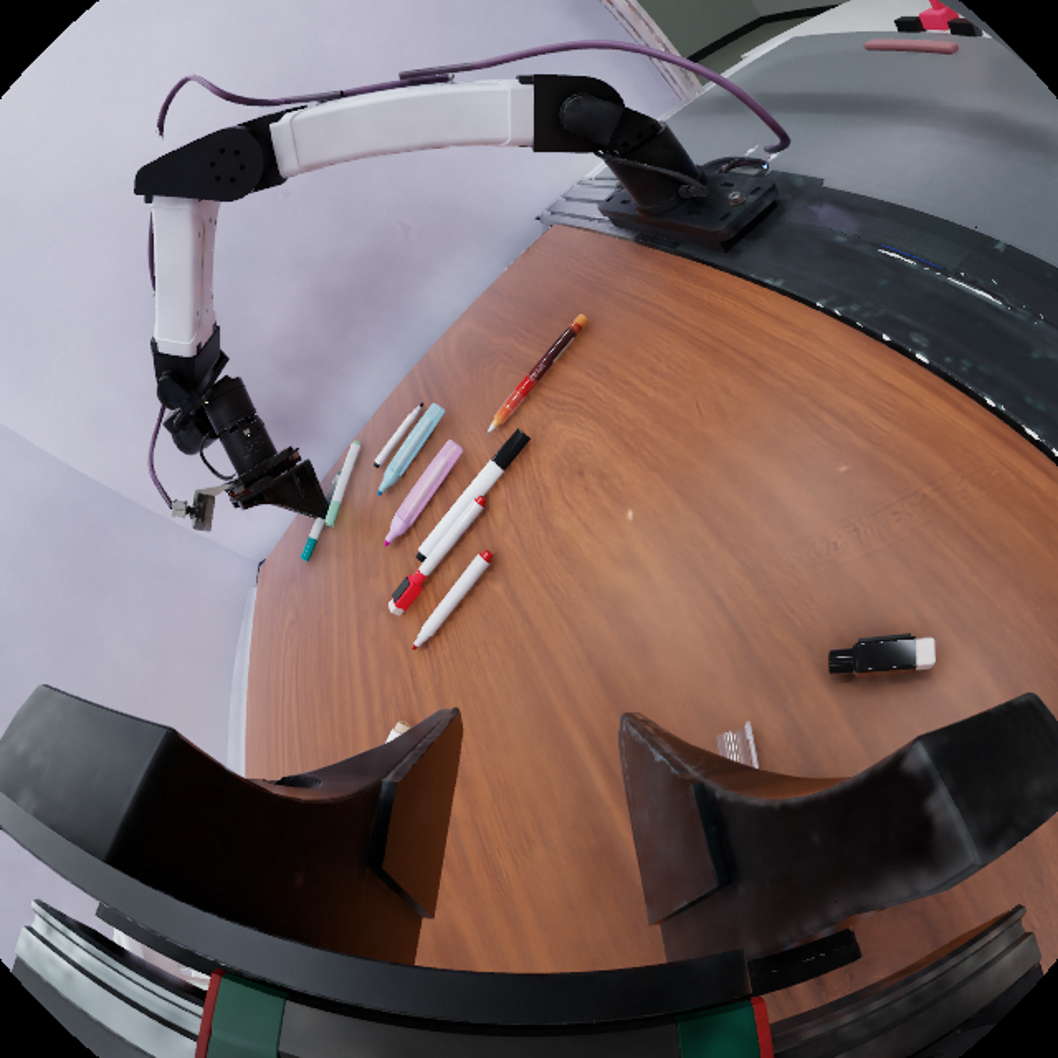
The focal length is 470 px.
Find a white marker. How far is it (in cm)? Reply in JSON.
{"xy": [460, 506], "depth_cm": 33.7}
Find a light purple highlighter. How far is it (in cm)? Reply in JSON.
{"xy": [404, 516], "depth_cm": 38.5}
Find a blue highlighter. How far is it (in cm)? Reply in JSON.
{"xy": [402, 455], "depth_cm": 44.3}
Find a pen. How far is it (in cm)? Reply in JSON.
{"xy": [519, 390], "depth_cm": 35.6}
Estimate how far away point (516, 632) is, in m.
0.262
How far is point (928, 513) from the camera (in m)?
0.139
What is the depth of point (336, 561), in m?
0.481
